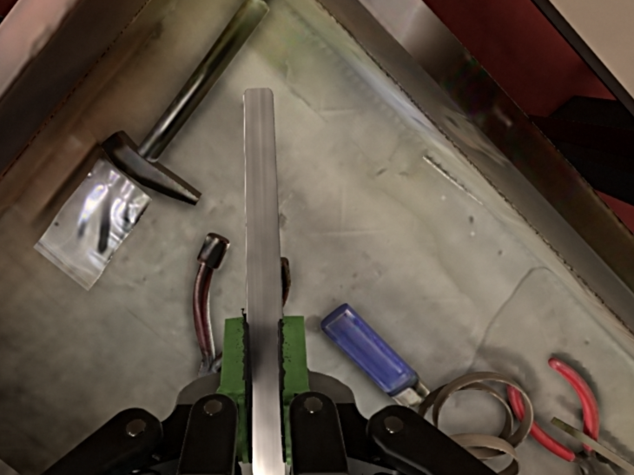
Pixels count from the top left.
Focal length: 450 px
the red-handled pliers at [591, 470] forward offset from fingertips along the tool axis: 0.099 m
the blue lighter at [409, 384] offset from fingertips: Right: 0.093 m; down: 0.110 m; forward: 0.103 m
fingertips to the hammer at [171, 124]: 0.142 m
offset from gripper axis to the red-handled pliers at [591, 470]: Right: 0.222 m; down: 0.176 m
